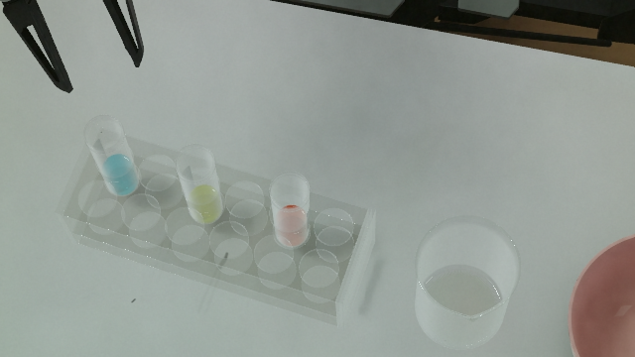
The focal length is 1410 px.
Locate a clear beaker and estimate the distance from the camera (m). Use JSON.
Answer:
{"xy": [472, 302], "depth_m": 1.139}

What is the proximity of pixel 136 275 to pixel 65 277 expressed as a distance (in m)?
0.058

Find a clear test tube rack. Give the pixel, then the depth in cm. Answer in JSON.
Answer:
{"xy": [101, 206], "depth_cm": 111.0}

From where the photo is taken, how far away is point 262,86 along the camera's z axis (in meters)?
1.225

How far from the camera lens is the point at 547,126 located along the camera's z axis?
1.201 metres

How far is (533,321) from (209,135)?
1.032 feet

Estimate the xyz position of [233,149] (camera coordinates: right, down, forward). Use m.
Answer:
(-0.071, -0.025, 1.203)

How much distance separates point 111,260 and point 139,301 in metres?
0.044

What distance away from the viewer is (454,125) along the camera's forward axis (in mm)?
1204

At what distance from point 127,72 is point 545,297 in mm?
408

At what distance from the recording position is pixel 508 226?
1.168 m

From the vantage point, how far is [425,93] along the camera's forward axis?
1.217 metres

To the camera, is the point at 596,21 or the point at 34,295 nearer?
the point at 34,295

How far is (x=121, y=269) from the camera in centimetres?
116.5

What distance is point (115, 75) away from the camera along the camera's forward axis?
1234 millimetres

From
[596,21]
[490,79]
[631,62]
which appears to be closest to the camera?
[490,79]

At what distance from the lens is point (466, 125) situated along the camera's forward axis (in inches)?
47.40

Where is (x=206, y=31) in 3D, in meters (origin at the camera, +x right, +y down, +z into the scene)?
(-0.098, -0.130, 1.248)

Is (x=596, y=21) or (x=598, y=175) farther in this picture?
(x=596, y=21)
